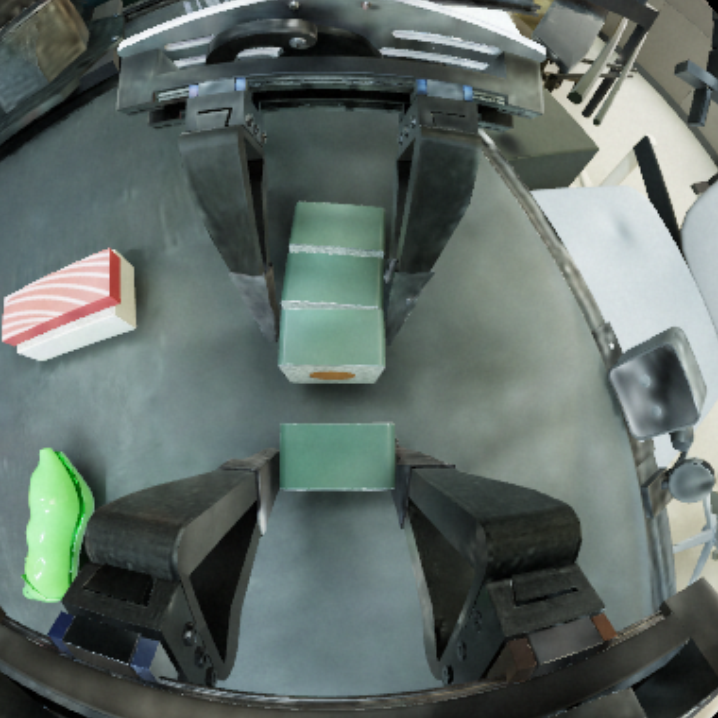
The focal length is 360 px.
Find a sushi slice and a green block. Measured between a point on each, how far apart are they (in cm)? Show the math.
Sushi slice: at (331, 331), depth ~ 12.5 cm
Green block: at (331, 448), depth ~ 10.9 cm
Offset in the image plane ~ 3.7 cm
Depth offset = 12.5 - 10.9 = 1.6 cm
Straight-line distance = sqrt(offset in the image plane**2 + depth offset**2) = sqrt(3.7**2 + 1.6**2) = 4.0 cm
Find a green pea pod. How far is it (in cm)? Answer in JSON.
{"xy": [46, 573], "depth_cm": 10.7}
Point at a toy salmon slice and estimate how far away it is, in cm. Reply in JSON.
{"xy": [68, 284], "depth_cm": 13.5}
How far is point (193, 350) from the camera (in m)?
0.162
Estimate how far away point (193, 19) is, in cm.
6.7
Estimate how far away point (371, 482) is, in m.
0.106
